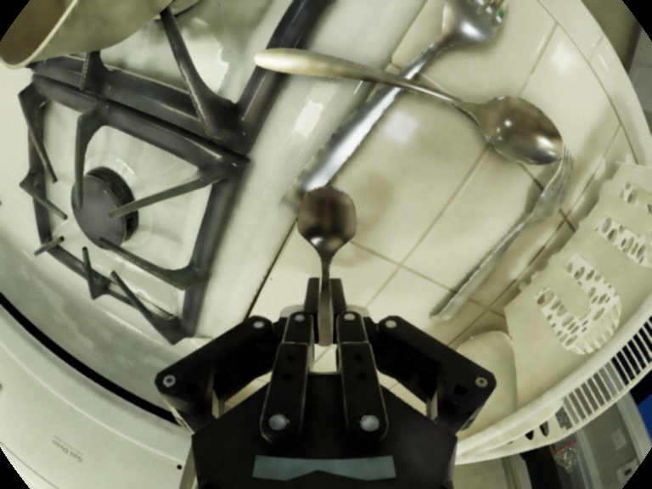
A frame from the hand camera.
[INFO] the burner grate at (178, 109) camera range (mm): 134
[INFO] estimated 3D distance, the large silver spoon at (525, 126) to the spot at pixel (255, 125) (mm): 169
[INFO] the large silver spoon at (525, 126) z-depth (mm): 122
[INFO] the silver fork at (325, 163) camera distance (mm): 144
